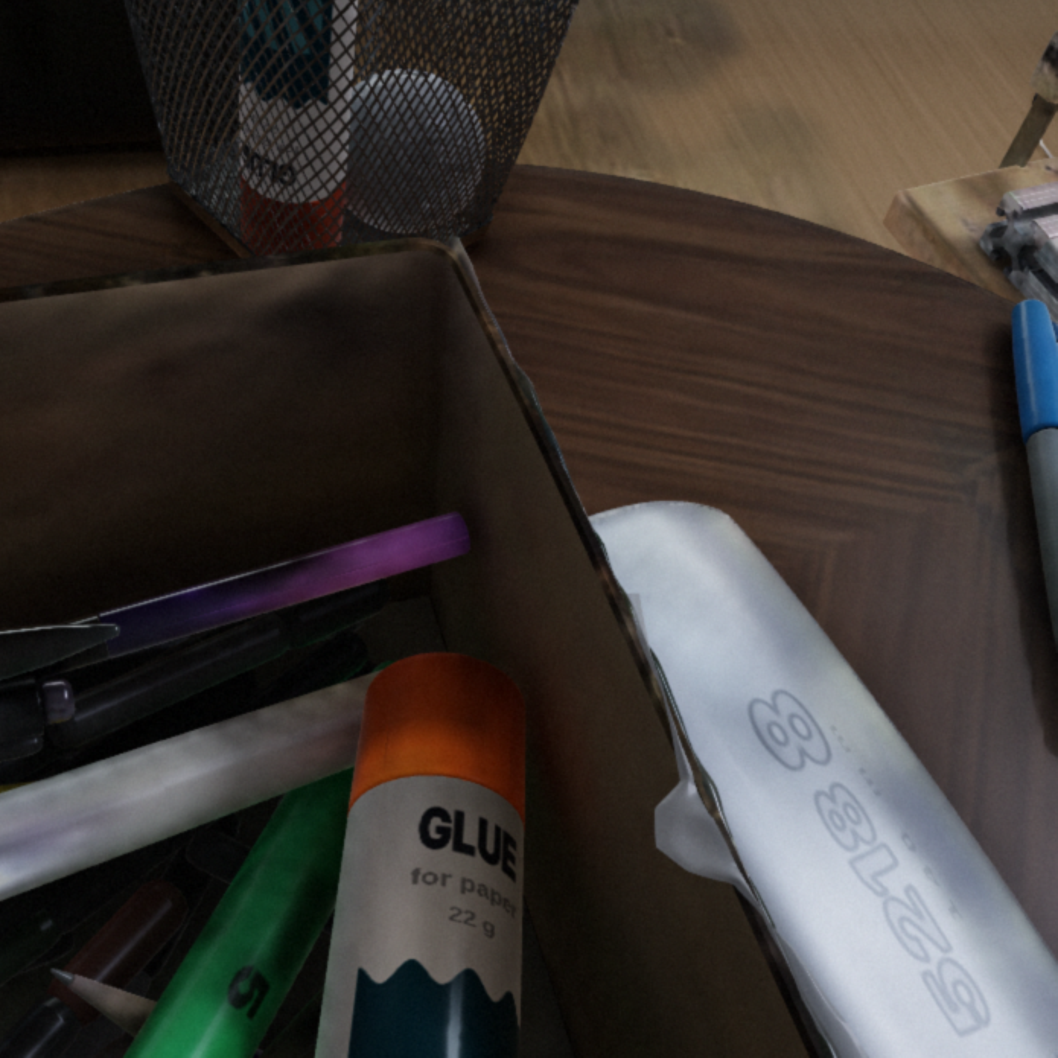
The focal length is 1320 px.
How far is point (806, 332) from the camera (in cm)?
36.8
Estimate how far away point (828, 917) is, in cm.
22.4
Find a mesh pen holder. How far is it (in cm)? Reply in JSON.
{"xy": [197, 188], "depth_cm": 34.8}
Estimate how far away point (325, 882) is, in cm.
21.0
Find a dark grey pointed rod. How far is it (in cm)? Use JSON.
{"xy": [9, 656], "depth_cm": 19.2}
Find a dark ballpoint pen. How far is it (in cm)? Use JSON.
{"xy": [52, 701], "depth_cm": 19.8}
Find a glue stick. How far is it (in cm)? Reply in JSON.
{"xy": [413, 932], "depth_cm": 17.2}
